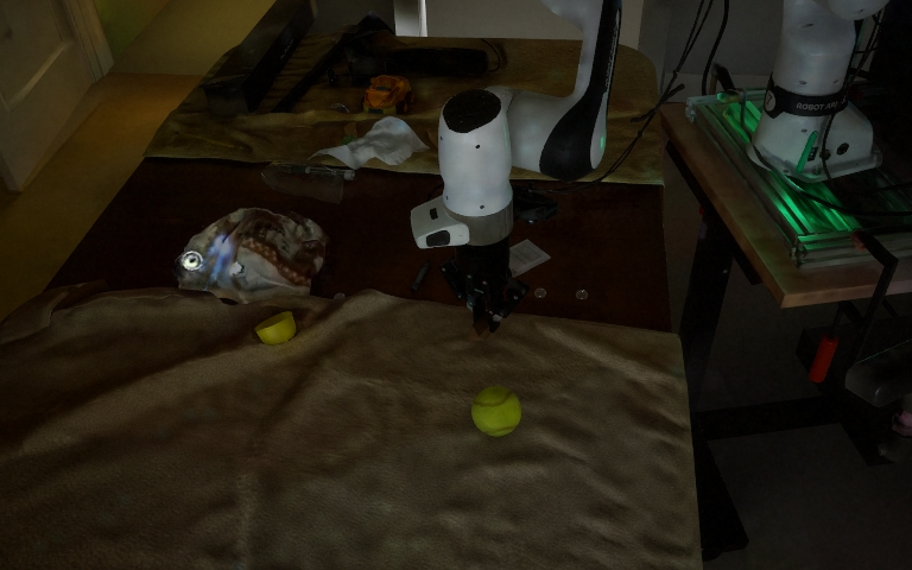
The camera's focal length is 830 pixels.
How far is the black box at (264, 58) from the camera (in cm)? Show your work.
True size ≈ 11.3 cm
Opposite edges: (243, 39), (280, 72)
Size in pixels = √((280 - 243)² + (72 - 39)²) = 50 px
Distance from the camera = focal length · true size / size in pixels = 830 · 11.3 / 50 = 187.6 cm
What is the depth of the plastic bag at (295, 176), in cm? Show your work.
True size ≈ 15.8 cm
Opposite edges: (262, 170), (343, 186)
Size in pixels = √((343 - 262)² + (186 - 170)²) = 83 px
Distance from the camera = focal length · true size / size in pixels = 830 · 15.8 / 83 = 158.0 cm
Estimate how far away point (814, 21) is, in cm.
128.7
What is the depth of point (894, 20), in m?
1.607
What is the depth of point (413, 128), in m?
1.662
